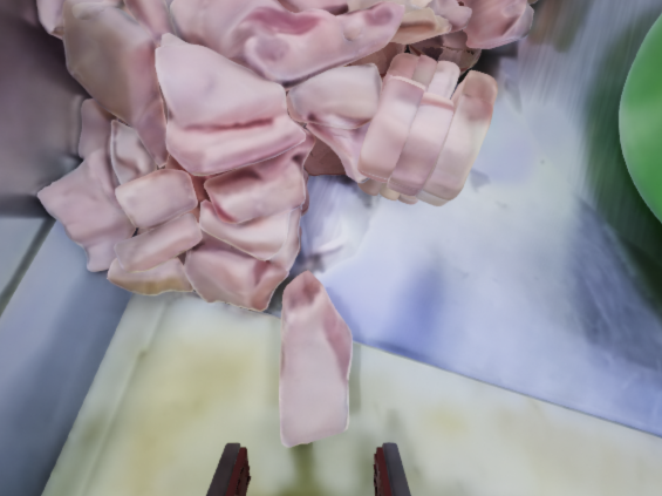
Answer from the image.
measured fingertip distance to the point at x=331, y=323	2.0 inches
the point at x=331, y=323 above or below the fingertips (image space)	above
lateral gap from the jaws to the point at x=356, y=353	right: 0.9 inches
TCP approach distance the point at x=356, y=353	2.6 inches
